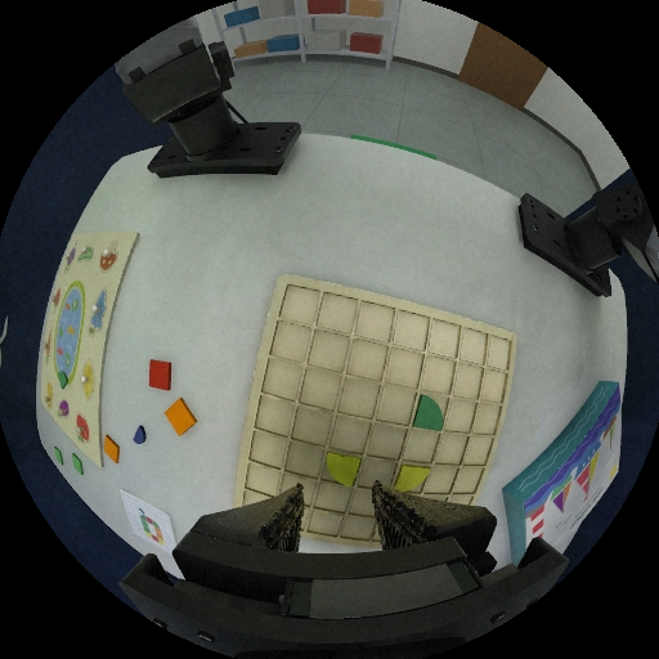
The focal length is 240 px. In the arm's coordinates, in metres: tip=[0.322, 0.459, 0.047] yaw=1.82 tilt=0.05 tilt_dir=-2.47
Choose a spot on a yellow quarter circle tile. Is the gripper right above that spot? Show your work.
Yellow quarter circle tile: at (345, 476)
Going straight down, the gripper lands at: (337, 460)
Offset right in the image ≈ 0.006 m
Offset up in the image ≈ -0.015 m
Image right, in the arm's axes = (cos(yaw), sin(yaw)) = (cos(1.82), sin(1.82)) = (-0.247, 0.969)
Image up, in the arm's axes = (-sin(yaw), cos(yaw)) = (-0.969, -0.247)
Move = offset right × image right + offset up × image up = 0.006 × (-0.247, 0.969) + (-0.015) × (-0.969, -0.247) = (0.013, 0.010) m
Target = tip + move = (0.322, 0.459) + (0.013, 0.010) = (0.335, 0.469) m
Length of the move = √(0.013² + 0.010²) = 0.016 m
Lined up (within 0.02 m)? 0.016 < 0.02, so yes
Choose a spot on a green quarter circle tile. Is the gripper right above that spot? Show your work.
Green quarter circle tile: at (424, 415)
Going straight down, the gripper lands at: (337, 460)
Offset right in the image ≈ 0.066 m
Offset up in the image ≈ 0.034 m
Image right, in the arm's axes = (cos(yaw), sin(yaw)) = (cos(1.82), sin(1.82)) = (-0.247, 0.969)
Image up, in the arm's axes = (-sin(yaw), cos(yaw)) = (-0.969, -0.247)
Move = offset right × image right + offset up × image up = 0.066 × (-0.247, 0.969) + 0.034 × (-0.969, -0.247) = (-0.049, 0.056) m
Target = tip + move = (0.322, 0.459) + (-0.049, 0.056) = (0.273, 0.515) m
Length of the move = √((-0.049)² + 0.056²) = 0.074 m
Lined up (within 0.02 m)? 0.074 ≥ 0.02, so no
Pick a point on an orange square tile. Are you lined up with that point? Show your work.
Orange square tile: at (175, 416)
Going straight down, the gripper lands at: (337, 460)
Offset right in the image ≈ -0.143 m
Offset up in the image ≈ 0.023 m
Image right, in the arm's axes = (cos(yaw), sin(yaw)) = (cos(1.82), sin(1.82)) = (-0.247, 0.969)
Image up, in the arm's axes = (-sin(yaw), cos(yaw)) = (-0.969, -0.247)
Move = offset right × image right + offset up × image up = -0.143 × (-0.247, 0.969) + 0.023 × (-0.969, -0.247) = (0.013, -0.144) m
Target = tip + move = (0.322, 0.459) + (0.013, -0.144) = (0.335, 0.315) m
Length of the move = √(0.013² + (-0.144)²) = 0.145 m
Lined up (within 0.02 m)? 0.145 ≥ 0.02, so no
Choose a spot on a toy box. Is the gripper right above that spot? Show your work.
Toy box: at (537, 489)
Going straight down, the gripper lands at: (337, 460)
Offset right in the image ≈ 0.187 m
Offset up in the image ≈ -0.054 m
Image right, in the arm's axes = (cos(yaw), sin(yaw)) = (cos(1.82), sin(1.82)) = (-0.247, 0.969)
Image up, in the arm's axes = (-sin(yaw), cos(yaw)) = (-0.969, -0.247)
Move = offset right × image right + offset up × image up = 0.187 × (-0.247, 0.969) + (-0.054) × (-0.969, -0.247) = (0.006, 0.195) m
Target = tip + move = (0.322, 0.459) + (0.006, 0.195) = (0.328, 0.654) m
Length of the move = √(0.006² + 0.195²) = 0.195 m
Lined up (within 0.02 m)? 0.195 ≥ 0.02, so no
